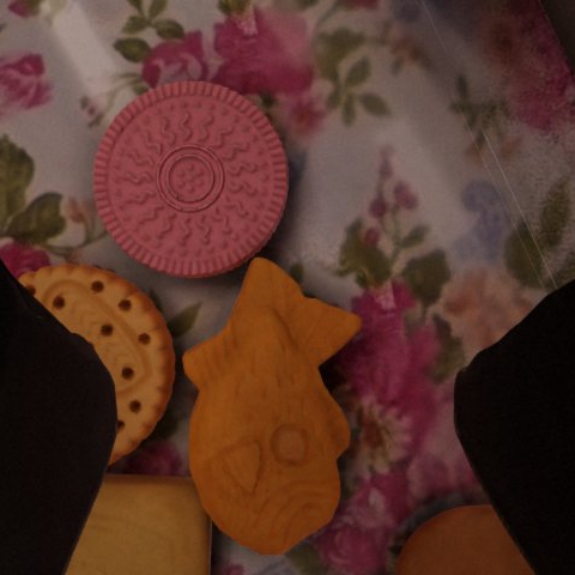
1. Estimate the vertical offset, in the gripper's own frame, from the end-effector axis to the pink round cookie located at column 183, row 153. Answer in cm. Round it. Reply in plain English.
Shift 2 cm up.
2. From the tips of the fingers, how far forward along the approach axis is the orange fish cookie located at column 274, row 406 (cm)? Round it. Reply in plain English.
Something like 3 cm.
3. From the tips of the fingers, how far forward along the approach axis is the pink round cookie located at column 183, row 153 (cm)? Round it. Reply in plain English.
Something like 6 cm.
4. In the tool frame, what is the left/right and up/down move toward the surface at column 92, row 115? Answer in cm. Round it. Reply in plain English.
You'd move 4 cm left and 3 cm up.
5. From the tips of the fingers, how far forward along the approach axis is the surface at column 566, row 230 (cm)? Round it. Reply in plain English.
Something like 5 cm.
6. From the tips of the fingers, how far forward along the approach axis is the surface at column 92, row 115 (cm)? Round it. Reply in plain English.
Something like 7 cm.
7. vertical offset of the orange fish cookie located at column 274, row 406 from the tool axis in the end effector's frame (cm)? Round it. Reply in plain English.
Shift 3 cm down.
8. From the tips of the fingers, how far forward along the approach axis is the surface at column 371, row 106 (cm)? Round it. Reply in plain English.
Something like 7 cm.
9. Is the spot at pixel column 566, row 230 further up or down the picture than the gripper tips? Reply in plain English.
The spot at pixel column 566, row 230 is further up in the picture.
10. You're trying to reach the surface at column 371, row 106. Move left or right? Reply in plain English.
Right, as far as I can tell.
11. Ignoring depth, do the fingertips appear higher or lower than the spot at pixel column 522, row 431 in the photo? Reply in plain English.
In the photo, the fingertips appear higher than the spot at pixel column 522, row 431.
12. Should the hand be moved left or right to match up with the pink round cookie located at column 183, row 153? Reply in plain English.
Left, that's it.
